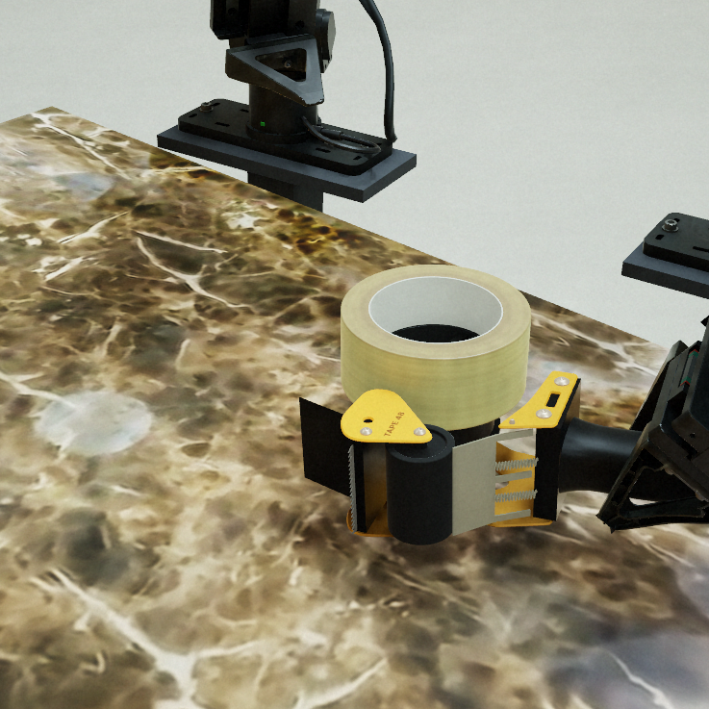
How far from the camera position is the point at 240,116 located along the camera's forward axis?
50.11 inches

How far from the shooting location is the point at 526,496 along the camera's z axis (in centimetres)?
73.6

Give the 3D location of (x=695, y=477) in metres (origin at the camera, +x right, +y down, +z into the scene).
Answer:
(0.167, 0.061, 0.668)

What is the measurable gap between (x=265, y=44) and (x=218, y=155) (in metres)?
0.35

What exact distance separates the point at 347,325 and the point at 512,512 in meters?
0.14

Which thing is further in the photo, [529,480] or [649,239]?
[649,239]

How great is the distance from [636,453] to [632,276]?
0.41m

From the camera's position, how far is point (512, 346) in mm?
755

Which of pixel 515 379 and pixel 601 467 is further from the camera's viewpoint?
pixel 515 379

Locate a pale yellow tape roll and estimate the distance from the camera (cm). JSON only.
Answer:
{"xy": [501, 317], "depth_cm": 77.5}

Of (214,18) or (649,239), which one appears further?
(649,239)

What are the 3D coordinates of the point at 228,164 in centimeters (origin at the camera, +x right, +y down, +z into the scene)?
(-11.4, -17.2, 122.7)

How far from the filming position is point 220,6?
88.2 cm

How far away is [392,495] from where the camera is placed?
71.9 cm

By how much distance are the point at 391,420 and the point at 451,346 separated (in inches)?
2.30

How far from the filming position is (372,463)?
73.1cm

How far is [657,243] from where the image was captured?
106.3 cm

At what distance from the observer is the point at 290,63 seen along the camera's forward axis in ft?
2.96
